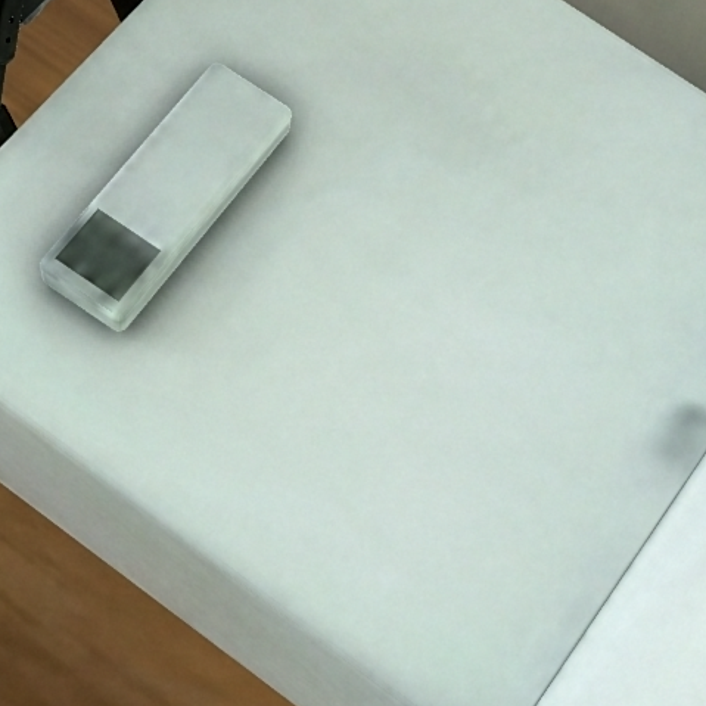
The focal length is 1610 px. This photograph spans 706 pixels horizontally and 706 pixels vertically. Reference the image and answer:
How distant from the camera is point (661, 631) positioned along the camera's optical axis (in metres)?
0.393

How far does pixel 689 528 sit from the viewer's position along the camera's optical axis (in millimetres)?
506

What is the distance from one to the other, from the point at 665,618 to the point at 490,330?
0.904 feet

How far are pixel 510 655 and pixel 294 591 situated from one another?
0.086 meters

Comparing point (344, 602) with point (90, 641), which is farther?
point (90, 641)

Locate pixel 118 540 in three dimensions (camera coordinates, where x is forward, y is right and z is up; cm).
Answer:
(69.9, -10.2, -8.1)

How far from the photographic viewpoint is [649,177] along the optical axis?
27.67 inches

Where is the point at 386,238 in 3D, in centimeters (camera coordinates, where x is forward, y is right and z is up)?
(67.9, 1.4, 4.8)

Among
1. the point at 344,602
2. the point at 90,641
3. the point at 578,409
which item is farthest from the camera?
the point at 90,641

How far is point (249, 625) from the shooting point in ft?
2.194

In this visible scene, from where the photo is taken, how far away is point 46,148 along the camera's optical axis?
679mm

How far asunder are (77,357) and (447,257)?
159mm

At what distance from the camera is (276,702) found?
4.039ft

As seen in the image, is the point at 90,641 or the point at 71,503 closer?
the point at 71,503

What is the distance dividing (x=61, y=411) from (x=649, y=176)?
27.3 centimetres

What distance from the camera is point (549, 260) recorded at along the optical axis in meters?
0.682

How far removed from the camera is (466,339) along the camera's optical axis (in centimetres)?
66.5
